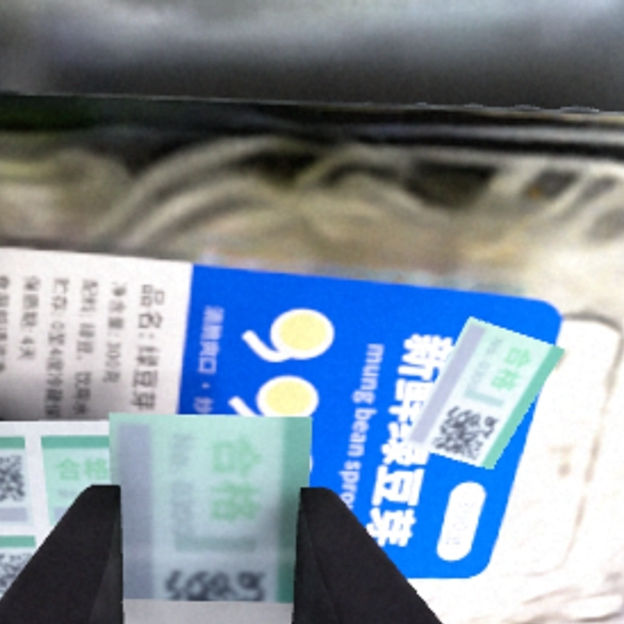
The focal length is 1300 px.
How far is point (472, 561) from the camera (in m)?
0.24
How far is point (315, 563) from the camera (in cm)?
9.7
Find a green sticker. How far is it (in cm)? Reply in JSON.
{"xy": [215, 499], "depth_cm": 11.3}
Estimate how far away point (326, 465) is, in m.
0.23
